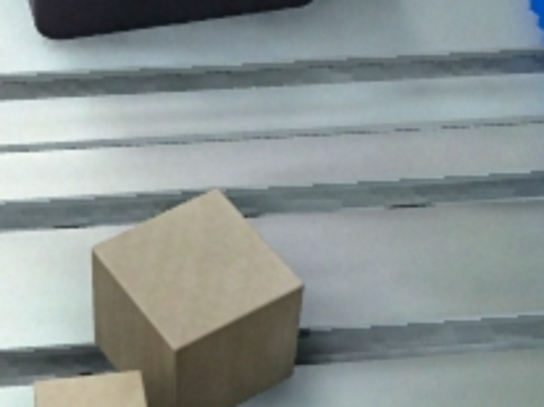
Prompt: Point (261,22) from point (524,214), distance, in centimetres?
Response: 8.2 cm

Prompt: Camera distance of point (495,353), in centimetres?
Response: 31.9 cm

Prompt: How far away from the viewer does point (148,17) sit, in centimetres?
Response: 37.4 cm

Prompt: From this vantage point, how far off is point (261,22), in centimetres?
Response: 38.2 cm

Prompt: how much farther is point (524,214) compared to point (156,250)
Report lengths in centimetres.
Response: 5.3 cm

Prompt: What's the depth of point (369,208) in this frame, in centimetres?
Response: 35.5 cm

